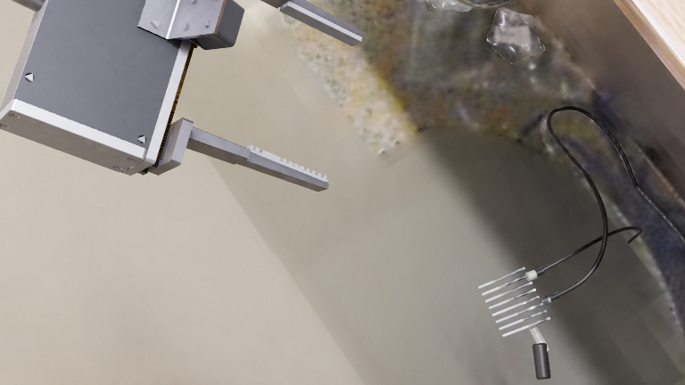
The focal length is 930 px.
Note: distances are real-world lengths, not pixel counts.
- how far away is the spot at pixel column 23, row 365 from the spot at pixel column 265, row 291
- 41 centimetres.
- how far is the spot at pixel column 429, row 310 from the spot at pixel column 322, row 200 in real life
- 26 centimetres.
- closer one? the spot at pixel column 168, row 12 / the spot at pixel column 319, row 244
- The spot at pixel column 168, row 12.
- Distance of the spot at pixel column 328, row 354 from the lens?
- 154 centimetres.
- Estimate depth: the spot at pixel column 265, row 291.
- 156 centimetres.
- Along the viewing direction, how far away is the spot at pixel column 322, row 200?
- 160 centimetres.
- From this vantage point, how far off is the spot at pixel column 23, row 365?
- 151 centimetres.
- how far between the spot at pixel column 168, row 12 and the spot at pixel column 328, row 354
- 110 centimetres.
